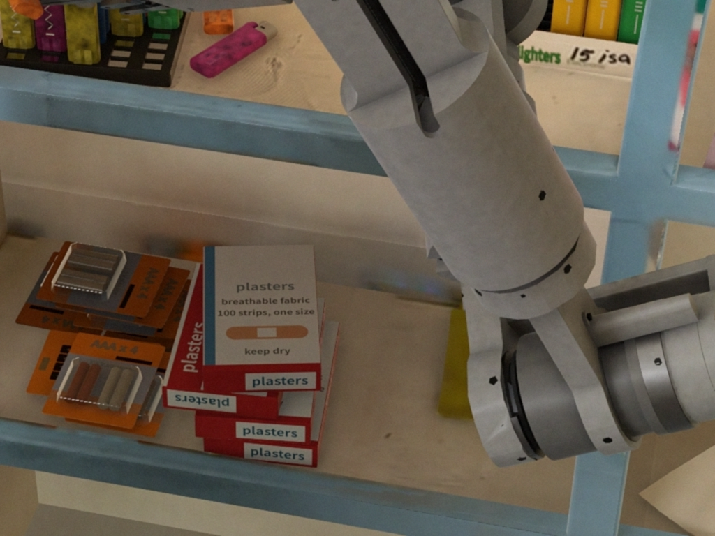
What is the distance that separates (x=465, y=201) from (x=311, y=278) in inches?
33.85

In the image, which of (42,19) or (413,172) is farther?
(42,19)

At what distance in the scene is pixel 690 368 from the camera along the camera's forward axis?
3.359 ft

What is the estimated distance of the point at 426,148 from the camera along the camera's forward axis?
2.926ft

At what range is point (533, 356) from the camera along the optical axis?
3.472ft

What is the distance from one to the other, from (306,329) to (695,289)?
683mm

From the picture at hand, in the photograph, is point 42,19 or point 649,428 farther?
point 42,19

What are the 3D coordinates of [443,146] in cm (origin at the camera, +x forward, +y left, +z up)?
(89.2, -3.8, 5.4)

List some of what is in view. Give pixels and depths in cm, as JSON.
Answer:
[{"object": "plaster box", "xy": [290, 421], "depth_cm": 171.2}, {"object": "battery pack", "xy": [125, 277], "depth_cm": 185.9}, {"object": "yellow lighter", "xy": [77, 26], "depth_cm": 149.8}]

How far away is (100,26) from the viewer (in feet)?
5.013

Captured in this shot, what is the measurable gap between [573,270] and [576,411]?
0.103 m

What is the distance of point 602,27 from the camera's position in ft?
5.033

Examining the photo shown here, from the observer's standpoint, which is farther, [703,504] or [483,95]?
[703,504]

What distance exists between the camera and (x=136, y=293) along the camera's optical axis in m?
1.843

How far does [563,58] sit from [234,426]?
1.411 feet

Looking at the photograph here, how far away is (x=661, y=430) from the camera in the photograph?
1048mm

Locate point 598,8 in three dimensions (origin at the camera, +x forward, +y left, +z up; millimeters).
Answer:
(1524, -182, 196)

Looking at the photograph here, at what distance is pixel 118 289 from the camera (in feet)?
6.058
